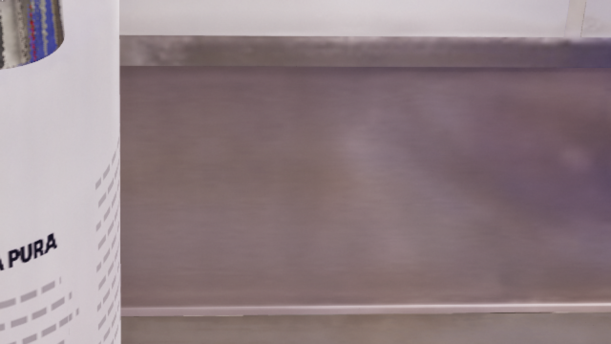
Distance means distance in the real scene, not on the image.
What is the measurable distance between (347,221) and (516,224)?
48mm

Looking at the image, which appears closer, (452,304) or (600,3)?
(600,3)

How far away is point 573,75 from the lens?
2.062ft

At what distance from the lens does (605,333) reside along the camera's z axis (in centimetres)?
67.9

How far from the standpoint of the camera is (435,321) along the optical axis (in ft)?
2.227

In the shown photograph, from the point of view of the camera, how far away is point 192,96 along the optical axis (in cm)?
62.5

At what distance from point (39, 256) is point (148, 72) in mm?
88

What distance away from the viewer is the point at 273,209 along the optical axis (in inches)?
25.71

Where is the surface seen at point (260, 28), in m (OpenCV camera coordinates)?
(-0.012, -0.037, 0.607)

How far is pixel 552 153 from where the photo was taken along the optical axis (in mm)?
646

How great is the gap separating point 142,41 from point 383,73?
0.065 metres

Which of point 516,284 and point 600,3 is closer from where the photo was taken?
point 600,3

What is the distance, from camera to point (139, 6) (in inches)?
23.62

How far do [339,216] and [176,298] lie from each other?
55 mm

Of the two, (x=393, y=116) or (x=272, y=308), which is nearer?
(x=393, y=116)

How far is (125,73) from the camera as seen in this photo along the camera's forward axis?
24.34 inches

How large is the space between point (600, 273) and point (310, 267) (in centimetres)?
8.5

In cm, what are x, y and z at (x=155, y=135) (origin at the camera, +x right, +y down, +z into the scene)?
(-4.1, -1.0, 63.3)

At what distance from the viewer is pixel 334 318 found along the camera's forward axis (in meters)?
0.678

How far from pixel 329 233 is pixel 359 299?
0.028 metres

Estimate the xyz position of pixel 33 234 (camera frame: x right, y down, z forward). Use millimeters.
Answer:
(-63, 14, 540)
